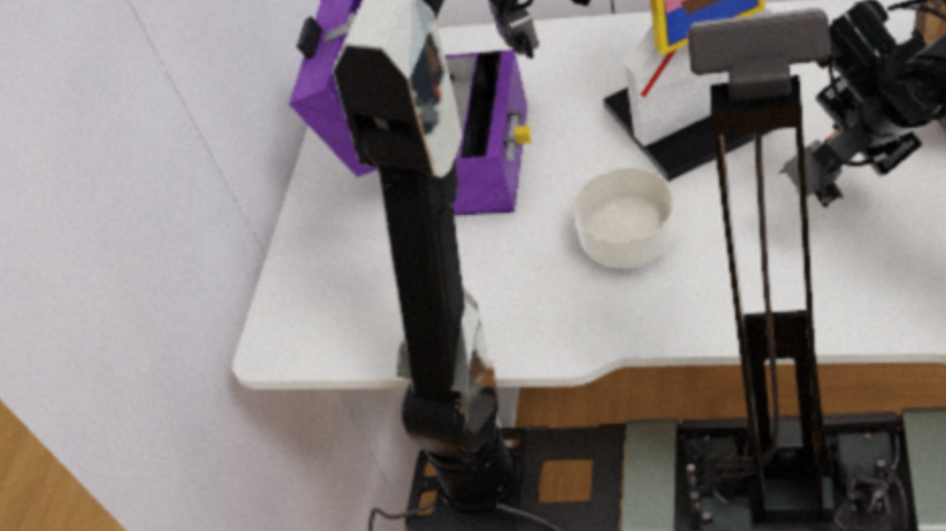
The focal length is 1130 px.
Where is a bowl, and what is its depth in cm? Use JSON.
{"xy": [637, 230], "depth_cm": 127.5}
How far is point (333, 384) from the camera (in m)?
1.23
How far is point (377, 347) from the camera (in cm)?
124.5
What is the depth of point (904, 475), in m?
1.18
